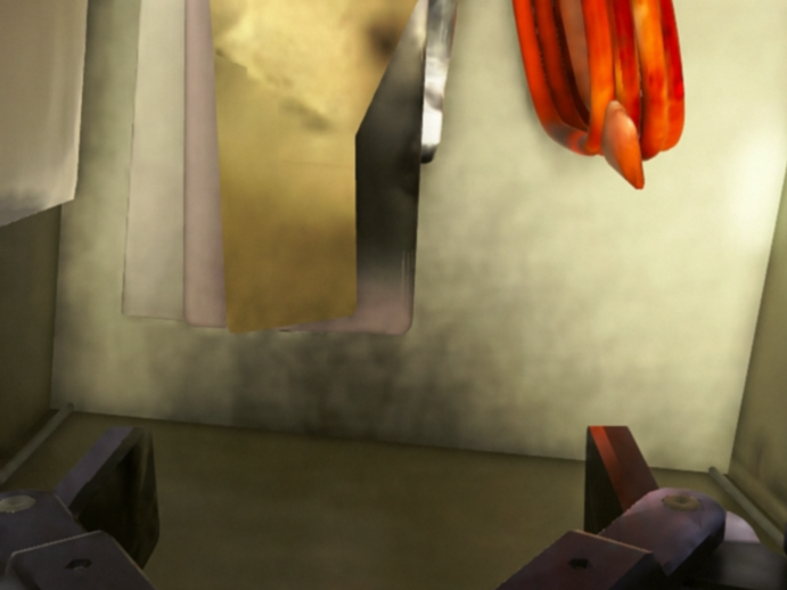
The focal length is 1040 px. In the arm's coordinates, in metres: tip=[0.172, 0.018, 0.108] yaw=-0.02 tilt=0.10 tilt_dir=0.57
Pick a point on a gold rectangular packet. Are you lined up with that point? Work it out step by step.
Gold rectangular packet: pixel (324, 60)
Going straight down, the gripper lands at: (364, 291)
Gap right in the picture ≈ -0.013 m
Gap up in the picture ≈ 0.079 m
Picture right, in the arm's axes = (cos(yaw), sin(yaw)) = (cos(-0.02), sin(-0.02)) = (1.000, -0.020)
Picture up, in the arm's axes = (-sin(yaw), cos(yaw)) = (0.020, 1.000)
Move = gap right · picture right + gap up · picture up = -0.013 · (1.000, -0.020) + 0.079 · (0.020, 1.000) = (-0.011, 0.079) m
New position = tip + move = (0.172, 0.018) + (-0.011, 0.079) = (0.161, 0.097) m
Distance to move = √((-0.011)² + 0.079²) = 0.080 m
Lined up (within 0.02 m)? 0.080 ≥ 0.02, so no
